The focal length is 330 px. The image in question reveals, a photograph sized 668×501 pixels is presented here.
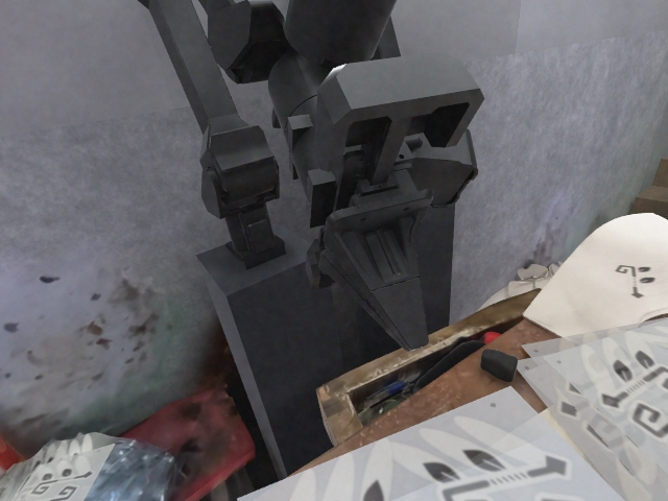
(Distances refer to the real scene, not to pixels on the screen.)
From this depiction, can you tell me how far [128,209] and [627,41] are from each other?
4.822 ft

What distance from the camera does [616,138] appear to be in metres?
1.226

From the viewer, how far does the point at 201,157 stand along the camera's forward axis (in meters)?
0.387

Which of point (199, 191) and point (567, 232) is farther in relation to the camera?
point (567, 232)

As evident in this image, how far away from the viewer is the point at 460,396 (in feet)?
0.996

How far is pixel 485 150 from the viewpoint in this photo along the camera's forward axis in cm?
89.1

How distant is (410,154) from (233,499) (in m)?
0.640

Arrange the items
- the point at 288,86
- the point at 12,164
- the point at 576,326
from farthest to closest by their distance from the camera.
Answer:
the point at 12,164
the point at 576,326
the point at 288,86

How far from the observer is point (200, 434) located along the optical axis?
631mm

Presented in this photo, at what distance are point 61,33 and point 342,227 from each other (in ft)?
1.648

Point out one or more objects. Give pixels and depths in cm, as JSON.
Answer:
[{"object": "translucent patterned sheet", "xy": [637, 455], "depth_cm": 23.7}]

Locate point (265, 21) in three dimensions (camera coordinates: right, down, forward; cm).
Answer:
(-4.2, -14.1, 20.5)

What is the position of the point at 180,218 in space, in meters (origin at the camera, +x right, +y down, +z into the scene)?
(-0.262, -0.054, 0.569)

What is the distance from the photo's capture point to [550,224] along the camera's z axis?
3.954 feet

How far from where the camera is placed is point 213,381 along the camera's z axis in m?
0.724

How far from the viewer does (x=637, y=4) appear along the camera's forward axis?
3.294 ft

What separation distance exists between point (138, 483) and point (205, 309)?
11.14 inches

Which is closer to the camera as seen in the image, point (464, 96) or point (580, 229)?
point (464, 96)
